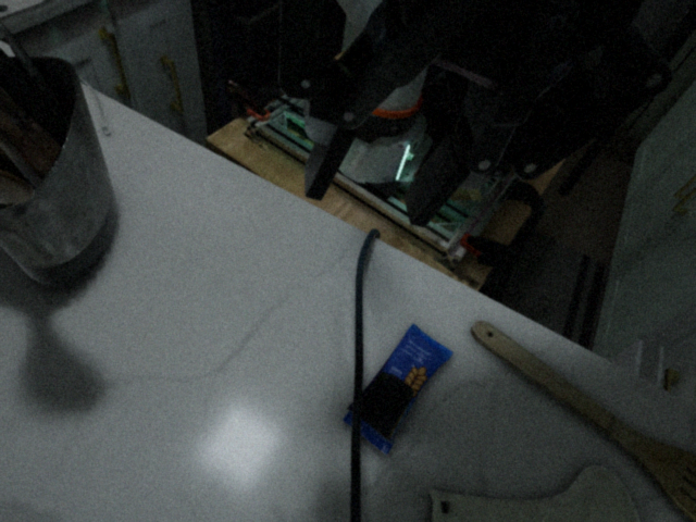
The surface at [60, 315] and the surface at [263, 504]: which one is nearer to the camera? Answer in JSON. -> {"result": "surface at [263, 504]"}
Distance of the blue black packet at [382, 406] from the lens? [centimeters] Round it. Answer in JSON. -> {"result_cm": 42}
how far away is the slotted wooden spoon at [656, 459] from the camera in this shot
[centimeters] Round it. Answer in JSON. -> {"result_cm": 43}
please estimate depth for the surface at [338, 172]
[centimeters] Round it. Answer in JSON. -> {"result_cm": 85}
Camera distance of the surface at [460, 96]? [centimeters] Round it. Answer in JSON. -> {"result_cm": 83}
